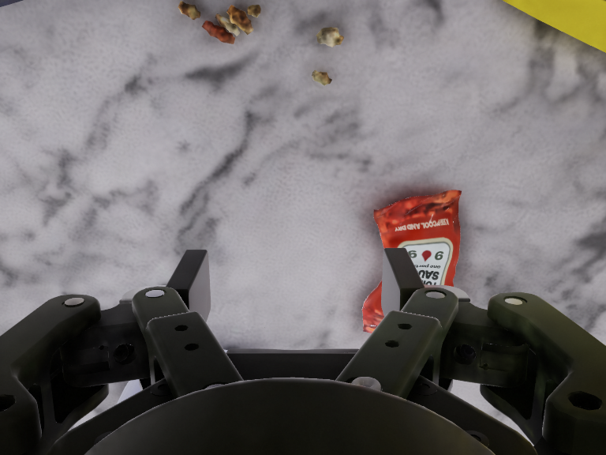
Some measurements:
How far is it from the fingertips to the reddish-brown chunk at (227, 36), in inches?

Distance is 3.4 inches.

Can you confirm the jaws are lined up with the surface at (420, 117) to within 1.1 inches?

Nope.

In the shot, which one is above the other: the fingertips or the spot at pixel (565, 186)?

The spot at pixel (565, 186) appears above the fingertips in the shot.

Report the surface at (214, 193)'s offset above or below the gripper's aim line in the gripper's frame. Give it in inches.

It's 0.6 inches up.

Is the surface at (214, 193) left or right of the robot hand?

Left, I think.

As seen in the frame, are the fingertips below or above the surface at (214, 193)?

In the frame, the fingertips are below the surface at (214, 193).

